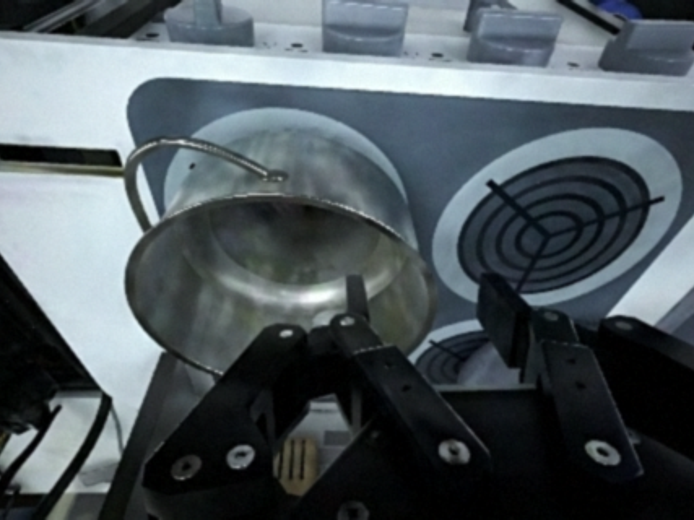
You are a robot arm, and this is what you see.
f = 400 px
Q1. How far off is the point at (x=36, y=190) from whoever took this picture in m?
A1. Somewhere near 0.182 m.

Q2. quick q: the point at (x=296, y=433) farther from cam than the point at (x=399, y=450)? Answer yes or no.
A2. Yes

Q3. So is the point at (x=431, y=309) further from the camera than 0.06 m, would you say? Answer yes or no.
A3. Yes

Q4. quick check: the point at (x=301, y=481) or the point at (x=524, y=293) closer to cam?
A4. The point at (x=524, y=293) is nearer.

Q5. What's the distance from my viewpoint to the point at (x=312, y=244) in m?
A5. Approximately 0.206 m.

